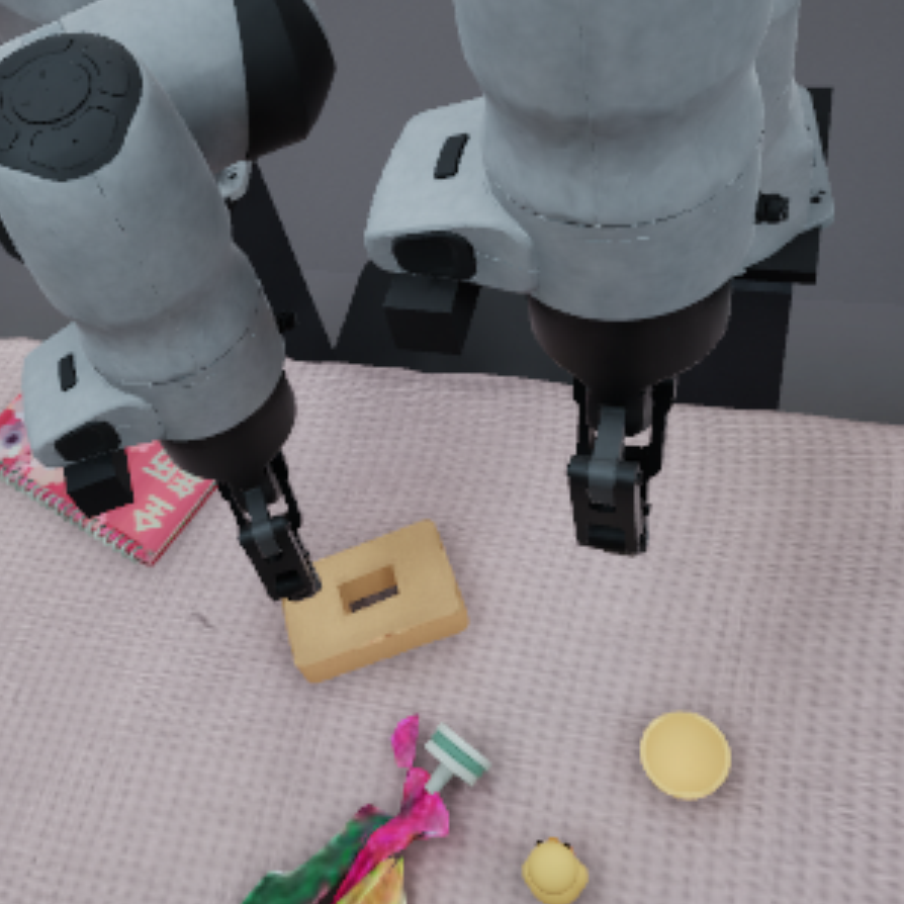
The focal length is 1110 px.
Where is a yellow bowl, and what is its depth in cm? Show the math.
Location: (699, 750)
Endpoints: (655, 785), (715, 725)
Size in pixels = sqrt((715 - 655)^2 + (785 - 725)^2) = 85 px
True size: about 4.9 cm
Distance from the camera = focal length * true size / size in pixels = 1110 * 4.9 / 85 = 64.0 cm
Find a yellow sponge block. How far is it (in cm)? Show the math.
Location: (426, 565)
Endpoints: (288, 631), (451, 572)
Size in pixels = sqrt((451 - 288)^2 + (631 - 572)^2) = 173 px
True size: about 11.4 cm
Distance from the camera = focal length * true size / size in pixels = 1110 * 11.4 / 173 = 73.1 cm
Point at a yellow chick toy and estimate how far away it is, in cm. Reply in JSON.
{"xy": [553, 881], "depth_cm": 59.2}
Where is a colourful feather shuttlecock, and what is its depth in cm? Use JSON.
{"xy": [374, 896], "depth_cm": 62.8}
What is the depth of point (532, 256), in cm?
35.8
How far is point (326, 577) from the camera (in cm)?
74.3
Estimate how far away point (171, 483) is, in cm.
84.4
